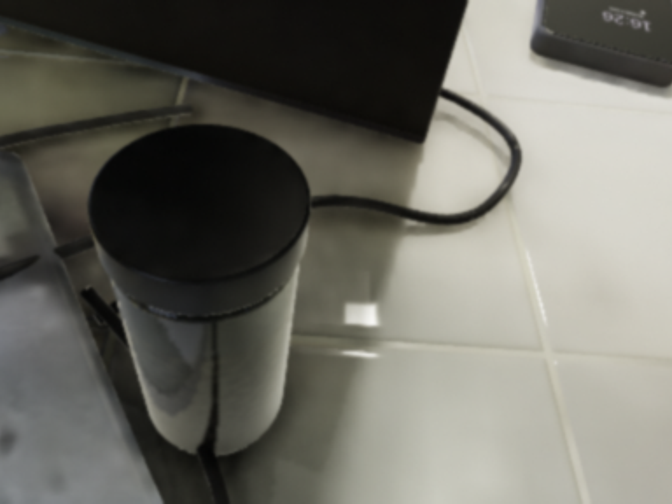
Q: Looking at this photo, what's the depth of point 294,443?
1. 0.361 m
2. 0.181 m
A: 2
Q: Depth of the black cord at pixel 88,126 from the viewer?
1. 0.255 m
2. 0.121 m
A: 1
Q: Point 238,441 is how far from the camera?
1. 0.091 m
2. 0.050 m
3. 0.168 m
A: 3
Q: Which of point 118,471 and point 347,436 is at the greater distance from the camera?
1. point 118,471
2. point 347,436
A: 2
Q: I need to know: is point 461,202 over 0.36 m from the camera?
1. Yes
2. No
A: 2
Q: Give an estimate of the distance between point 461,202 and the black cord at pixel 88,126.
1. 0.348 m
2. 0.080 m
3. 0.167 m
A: 3
